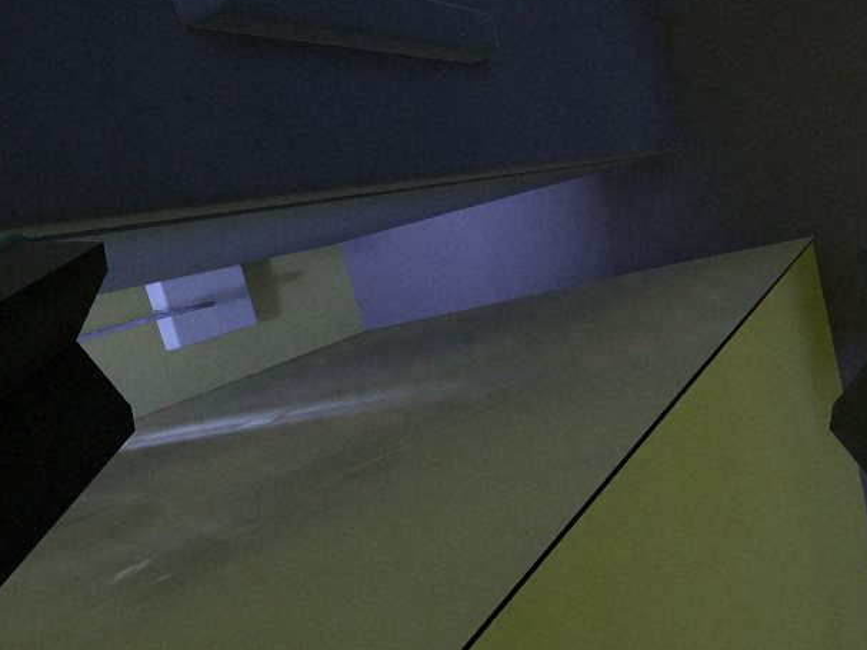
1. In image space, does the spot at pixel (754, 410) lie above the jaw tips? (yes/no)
No.
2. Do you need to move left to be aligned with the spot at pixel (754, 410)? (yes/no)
No.
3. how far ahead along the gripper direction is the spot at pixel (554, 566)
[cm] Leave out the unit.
10.4
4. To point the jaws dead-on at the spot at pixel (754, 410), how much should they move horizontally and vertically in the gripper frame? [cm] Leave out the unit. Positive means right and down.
(15.7, 18.9)
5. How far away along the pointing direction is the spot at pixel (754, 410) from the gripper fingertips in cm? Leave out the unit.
34.9
